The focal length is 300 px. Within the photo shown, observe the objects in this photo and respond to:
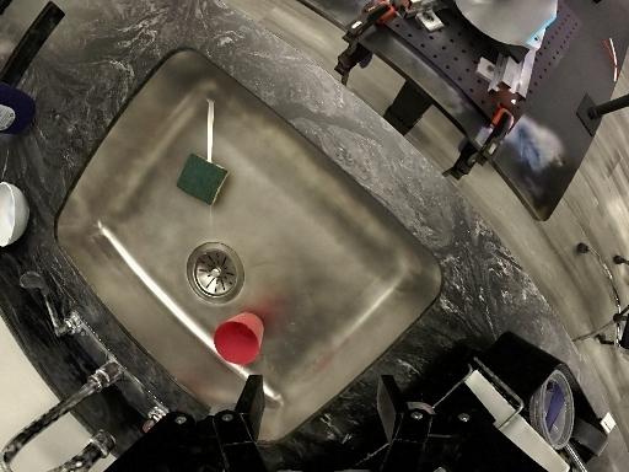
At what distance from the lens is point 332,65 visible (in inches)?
47.02

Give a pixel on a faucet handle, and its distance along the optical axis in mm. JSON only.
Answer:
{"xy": [36, 280], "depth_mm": 303}

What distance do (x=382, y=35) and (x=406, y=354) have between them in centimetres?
47.8

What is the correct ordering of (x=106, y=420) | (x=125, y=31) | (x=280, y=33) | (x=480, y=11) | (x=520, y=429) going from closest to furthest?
(x=520, y=429)
(x=480, y=11)
(x=106, y=420)
(x=125, y=31)
(x=280, y=33)

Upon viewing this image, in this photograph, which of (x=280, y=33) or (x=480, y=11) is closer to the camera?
(x=480, y=11)

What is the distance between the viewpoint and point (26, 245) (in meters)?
0.39

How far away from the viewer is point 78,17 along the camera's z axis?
0.35 m

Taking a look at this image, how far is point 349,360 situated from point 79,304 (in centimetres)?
46.3

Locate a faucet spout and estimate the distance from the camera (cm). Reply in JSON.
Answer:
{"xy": [59, 413], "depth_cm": 22.6}

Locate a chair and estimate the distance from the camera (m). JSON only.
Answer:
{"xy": [618, 320], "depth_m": 0.797}

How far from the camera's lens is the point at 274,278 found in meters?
0.52

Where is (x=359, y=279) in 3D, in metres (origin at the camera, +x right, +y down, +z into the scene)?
(0.078, 0.076, 0.514)

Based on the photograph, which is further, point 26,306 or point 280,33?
point 280,33

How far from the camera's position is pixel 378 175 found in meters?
0.36

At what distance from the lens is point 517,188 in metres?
0.40

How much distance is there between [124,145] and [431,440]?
22.49 inches

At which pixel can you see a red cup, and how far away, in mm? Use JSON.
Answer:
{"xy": [242, 328], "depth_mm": 528}

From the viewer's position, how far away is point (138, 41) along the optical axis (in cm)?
35.6

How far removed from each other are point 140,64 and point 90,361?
50.2 cm

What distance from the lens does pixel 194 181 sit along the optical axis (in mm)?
492

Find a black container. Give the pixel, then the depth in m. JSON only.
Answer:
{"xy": [579, 435], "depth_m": 0.180}

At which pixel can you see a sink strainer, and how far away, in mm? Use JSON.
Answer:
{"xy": [211, 273], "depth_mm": 531}

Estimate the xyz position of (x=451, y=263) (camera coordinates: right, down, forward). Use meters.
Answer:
(0.179, 0.036, 0.364)
